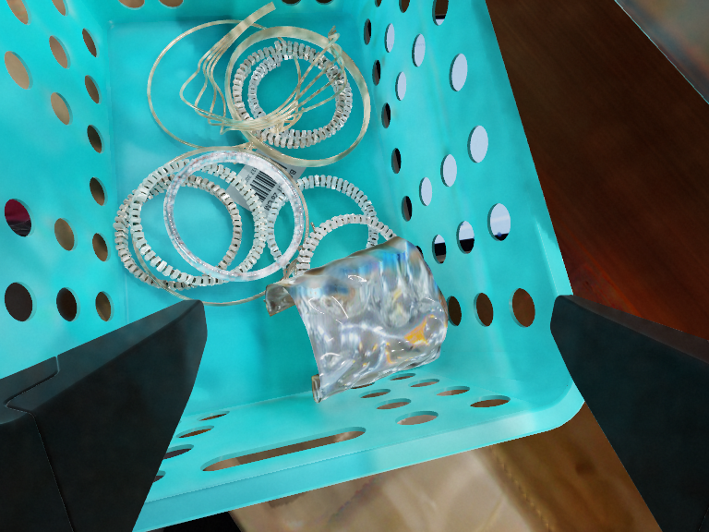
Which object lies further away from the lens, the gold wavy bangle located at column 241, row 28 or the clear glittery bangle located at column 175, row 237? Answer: The gold wavy bangle is more distant.
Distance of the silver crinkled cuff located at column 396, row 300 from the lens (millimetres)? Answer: 199 mm from the camera.
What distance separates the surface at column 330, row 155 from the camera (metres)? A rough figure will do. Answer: Maybe 0.28 m.
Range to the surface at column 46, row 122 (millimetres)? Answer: The camera is 209 mm from the surface at column 46, row 122.
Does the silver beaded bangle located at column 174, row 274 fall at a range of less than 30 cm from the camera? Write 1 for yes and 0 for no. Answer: 1
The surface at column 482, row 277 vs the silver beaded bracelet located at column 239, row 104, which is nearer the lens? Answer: The surface at column 482, row 277 is in front.
